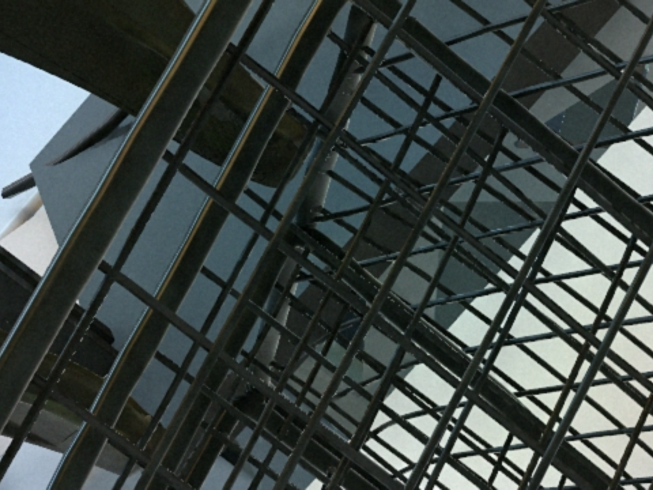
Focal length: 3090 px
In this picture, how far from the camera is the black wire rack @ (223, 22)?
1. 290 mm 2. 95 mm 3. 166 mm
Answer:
1
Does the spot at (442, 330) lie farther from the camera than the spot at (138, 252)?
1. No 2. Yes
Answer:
1
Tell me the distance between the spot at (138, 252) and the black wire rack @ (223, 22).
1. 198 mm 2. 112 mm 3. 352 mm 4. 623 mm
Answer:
4
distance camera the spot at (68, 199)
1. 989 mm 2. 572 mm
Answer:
1
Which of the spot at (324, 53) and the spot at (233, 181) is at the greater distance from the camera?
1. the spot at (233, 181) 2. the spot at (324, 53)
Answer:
2
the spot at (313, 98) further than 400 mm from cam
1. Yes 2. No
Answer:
1
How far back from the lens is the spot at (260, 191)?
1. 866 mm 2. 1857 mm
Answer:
1
